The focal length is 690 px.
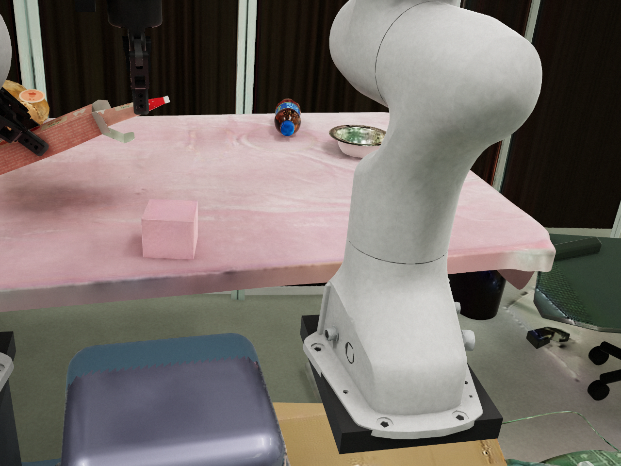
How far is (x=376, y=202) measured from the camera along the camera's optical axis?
0.679 metres

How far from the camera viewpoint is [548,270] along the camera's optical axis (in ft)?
3.660

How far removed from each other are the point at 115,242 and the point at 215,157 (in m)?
0.391

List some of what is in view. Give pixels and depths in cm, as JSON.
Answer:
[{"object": "toothpaste box", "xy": [63, 133], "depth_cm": 100.3}, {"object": "cola bottle", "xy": [289, 112], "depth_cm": 147.7}, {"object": "pink cube block", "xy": [177, 227], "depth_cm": 96.8}]

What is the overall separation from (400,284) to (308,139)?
843 mm

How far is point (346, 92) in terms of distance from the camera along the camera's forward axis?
1984 millimetres

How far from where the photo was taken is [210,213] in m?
1.134

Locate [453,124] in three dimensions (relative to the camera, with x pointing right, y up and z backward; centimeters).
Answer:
(11.9, 9.0, -57.3)

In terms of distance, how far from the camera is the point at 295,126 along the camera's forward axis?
1478 millimetres

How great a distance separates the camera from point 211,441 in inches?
25.09

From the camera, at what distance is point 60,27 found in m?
1.815

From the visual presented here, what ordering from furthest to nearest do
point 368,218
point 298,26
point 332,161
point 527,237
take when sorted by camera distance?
point 298,26
point 332,161
point 527,237
point 368,218

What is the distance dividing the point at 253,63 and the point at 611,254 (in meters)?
1.079

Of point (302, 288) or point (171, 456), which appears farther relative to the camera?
point (302, 288)

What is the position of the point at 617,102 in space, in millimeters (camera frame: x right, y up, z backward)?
(1091, 463, -2441)

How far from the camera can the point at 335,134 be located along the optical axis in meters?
1.420

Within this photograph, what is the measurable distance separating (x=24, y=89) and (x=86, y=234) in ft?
1.695

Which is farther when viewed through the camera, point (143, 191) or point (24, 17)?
point (24, 17)
